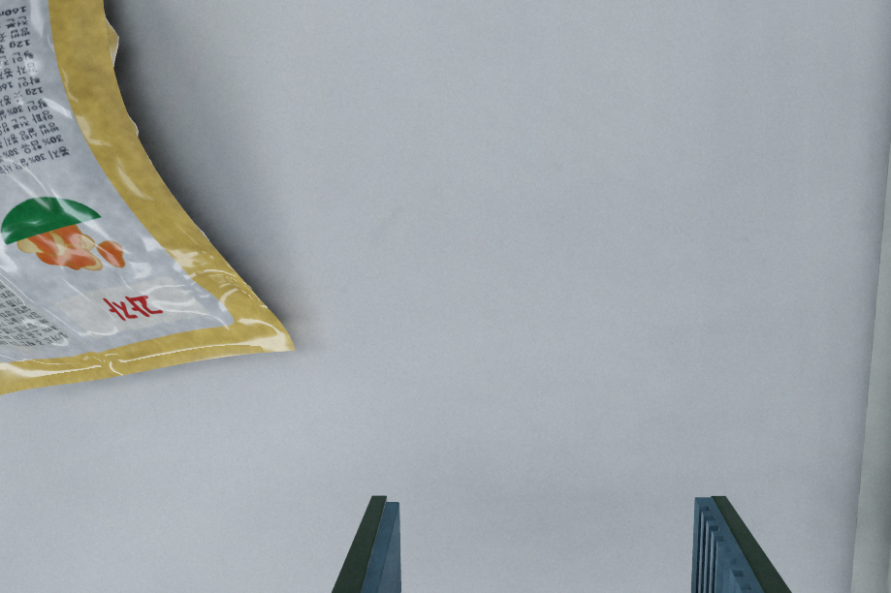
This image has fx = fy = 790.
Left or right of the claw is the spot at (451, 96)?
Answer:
Left, as far as I can tell.
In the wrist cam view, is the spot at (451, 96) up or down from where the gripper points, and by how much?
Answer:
Just 10.2 centimetres up.
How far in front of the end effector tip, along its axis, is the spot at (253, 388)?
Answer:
Roughly 19.0 centimetres ahead of the tips.
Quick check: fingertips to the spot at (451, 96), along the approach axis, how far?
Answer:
Close to 14.1 centimetres.
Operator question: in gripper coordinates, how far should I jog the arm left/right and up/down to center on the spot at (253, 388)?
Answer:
You'd move 12.7 centimetres left and 3.4 centimetres down.
